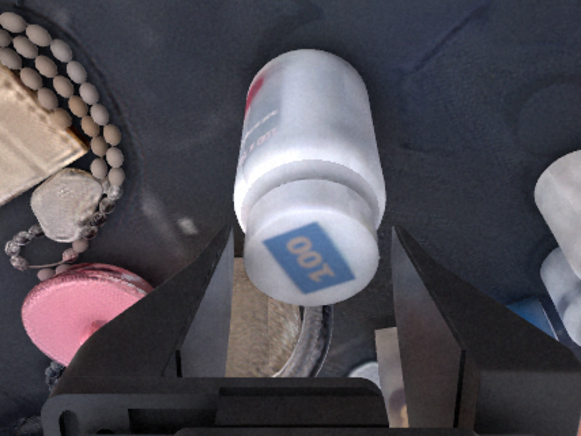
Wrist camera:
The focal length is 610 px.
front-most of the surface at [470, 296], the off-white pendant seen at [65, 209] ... surface at [470, 296]
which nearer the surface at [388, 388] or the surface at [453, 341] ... surface at [453, 341]
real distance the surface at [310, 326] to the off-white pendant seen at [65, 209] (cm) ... 13.1
